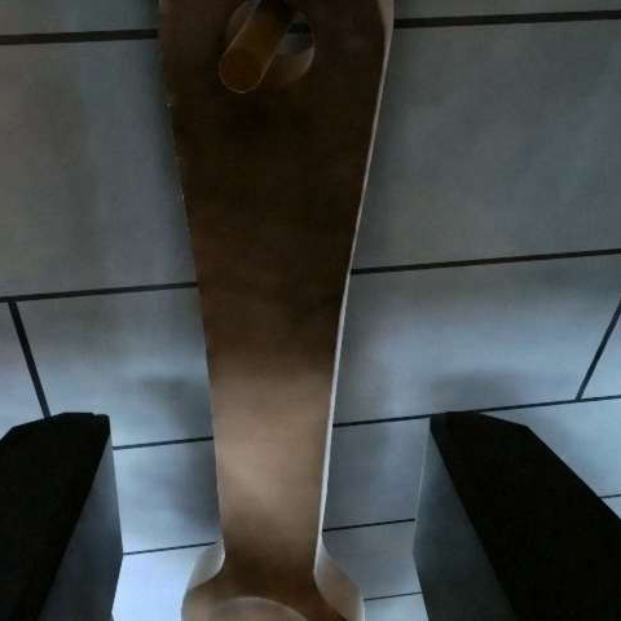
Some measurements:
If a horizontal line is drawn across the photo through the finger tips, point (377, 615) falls below it.
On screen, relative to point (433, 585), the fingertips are higher.
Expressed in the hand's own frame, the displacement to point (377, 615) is 2.9 centimeters right, 9.7 centimeters down and 5.4 centimeters forward.
